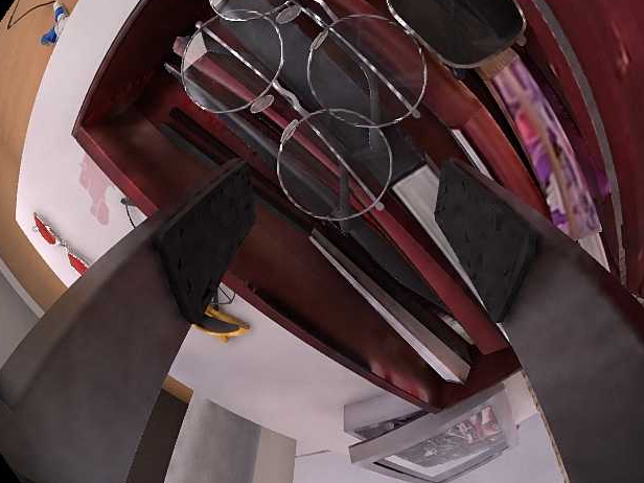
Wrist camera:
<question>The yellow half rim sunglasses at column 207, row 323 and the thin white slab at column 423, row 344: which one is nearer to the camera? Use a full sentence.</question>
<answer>For the yellow half rim sunglasses at column 207, row 323 versus the thin white slab at column 423, row 344, closer to the camera is the thin white slab.</answer>
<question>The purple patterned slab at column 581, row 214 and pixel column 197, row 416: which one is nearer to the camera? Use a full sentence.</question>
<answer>For the purple patterned slab at column 581, row 214 versus pixel column 197, row 416, closer to the camera is the purple patterned slab at column 581, row 214.</answer>
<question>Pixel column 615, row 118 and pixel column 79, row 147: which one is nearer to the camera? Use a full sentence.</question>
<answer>For pixel column 615, row 118 versus pixel column 79, row 147, closer to the camera is pixel column 615, row 118.</answer>
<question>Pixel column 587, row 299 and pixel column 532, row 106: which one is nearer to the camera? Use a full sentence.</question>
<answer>For pixel column 587, row 299 versus pixel column 532, row 106, closer to the camera is pixel column 587, row 299.</answer>
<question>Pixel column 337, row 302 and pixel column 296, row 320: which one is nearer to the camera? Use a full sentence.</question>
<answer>For pixel column 337, row 302 versus pixel column 296, row 320, closer to the camera is pixel column 296, row 320.</answer>
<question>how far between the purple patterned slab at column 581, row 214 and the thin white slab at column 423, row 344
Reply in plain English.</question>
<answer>Straight-line distance, the purple patterned slab at column 581, row 214 to the thin white slab at column 423, row 344: 14.7 centimeters.</answer>
